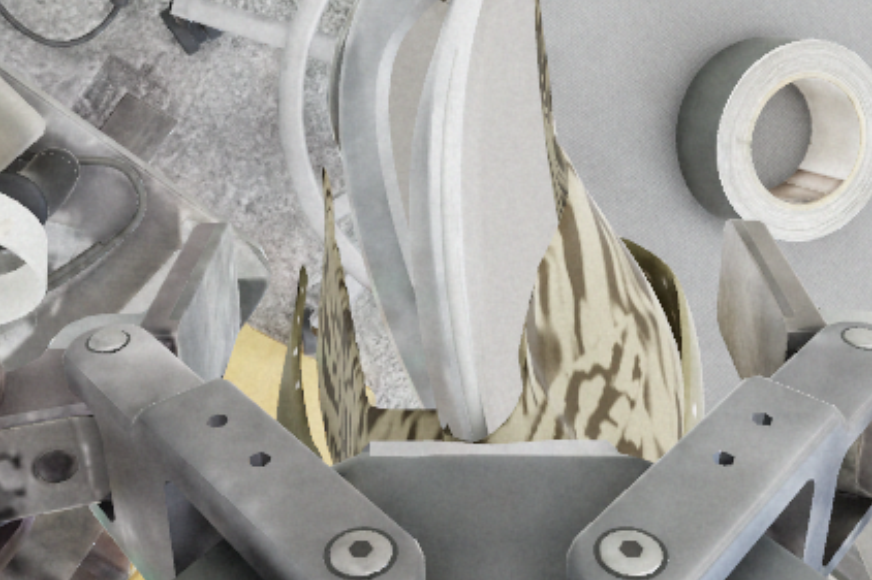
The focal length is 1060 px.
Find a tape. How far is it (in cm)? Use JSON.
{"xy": [724, 118], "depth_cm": 61.0}
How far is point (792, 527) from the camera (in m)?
0.123
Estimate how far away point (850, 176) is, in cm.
64.1
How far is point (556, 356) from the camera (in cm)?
22.4
